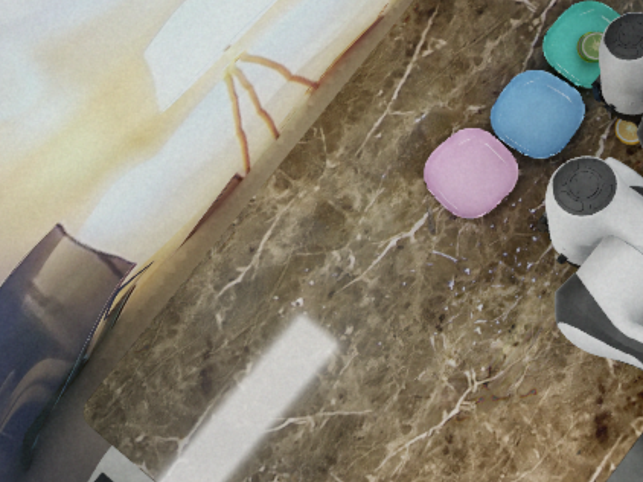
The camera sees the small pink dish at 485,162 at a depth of 2.19 meters.
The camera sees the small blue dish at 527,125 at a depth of 2.19 meters.
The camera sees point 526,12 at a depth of 2.25 meters.
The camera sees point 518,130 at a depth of 2.19 meters.
